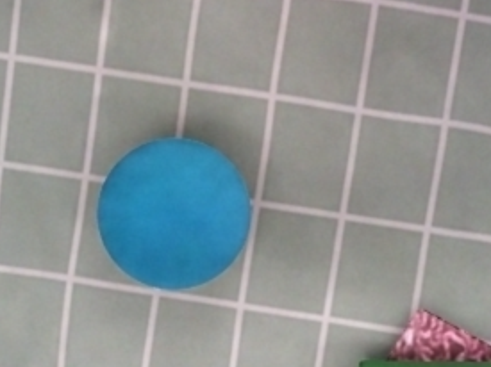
* **farther one between the pink patterned rectangle located at (425,339) and the blue ball:** the pink patterned rectangle
* **the pink patterned rectangle located at (425,339) ↔ the blue ball located at (156,205) distance:** 13.9 cm
* **the blue ball est. width:** 5.8 cm
